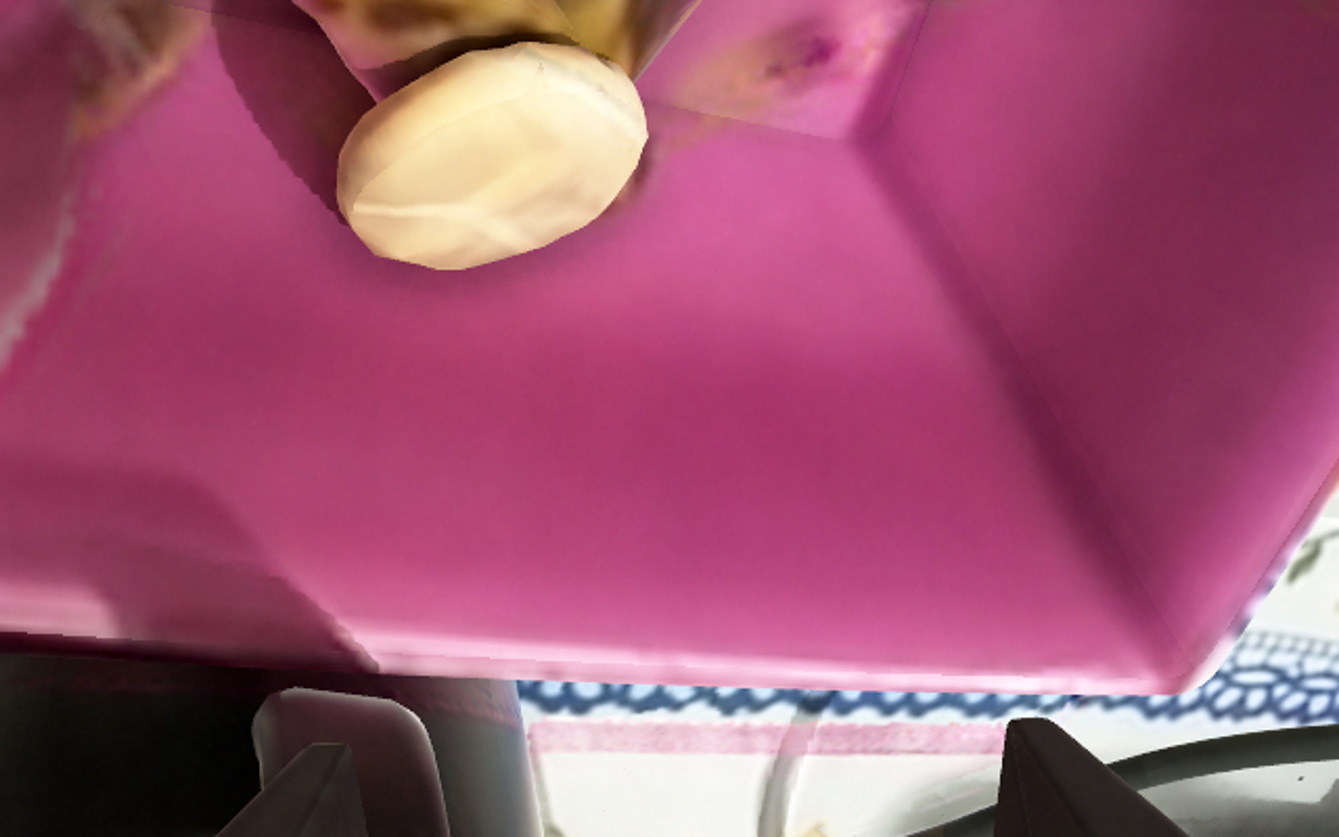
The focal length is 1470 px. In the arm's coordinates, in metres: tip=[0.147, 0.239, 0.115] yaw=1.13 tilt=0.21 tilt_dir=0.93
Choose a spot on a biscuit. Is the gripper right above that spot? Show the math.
Biscuit: pixel (467, 126)
Spot straight below the gripper: (498, 205)
Offset right in the picture: about -0.003 m
Offset up in the picture: about 0.014 m
Picture right, in the arm's axes = (cos(yaw), sin(yaw)) = (cos(1.13), sin(1.13)) = (0.427, 0.904)
Picture up, in the arm's axes = (-sin(yaw), cos(yaw)) = (-0.904, 0.427)
Move = offset right * picture right + offset up * picture up = -0.003 * (0.427, 0.904) + 0.014 * (-0.904, 0.427) = (-0.014, 0.003) m
New position = tip + move = (0.147, 0.239) + (-0.014, 0.003) = (0.133, 0.242) m
Length of the move = sqrt((-0.014)^2 + 0.003^2) = 0.014 m
Lined up (within 0.02 m)? 0.014 < 0.02, so yes
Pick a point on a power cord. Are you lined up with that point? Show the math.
Power cord: pixel (1206, 754)
Spot straight below the gripper: (498, 205)
Offset right in the picture: about 0.114 m
Offset up in the picture: about -0.114 m
Picture right, in the arm's axes = (cos(yaw), sin(yaw)) = (cos(1.13), sin(1.13)) = (0.427, 0.904)
Picture up, in the arm's axes = (-sin(yaw), cos(yaw)) = (-0.904, 0.427)
Move = offset right * picture right + offset up * picture up = 0.114 * (0.427, 0.904) + (-0.114) * (-0.904, 0.427) = (0.152, 0.054) m
New position = tip + move = (0.147, 0.239) + (0.152, 0.054) = (0.299, 0.293) m
Length of the move = sqrt(0.152^2 + 0.054^2) = 0.161 m
Lined up (within 0.02 m)? 0.161 >= 0.02, so no
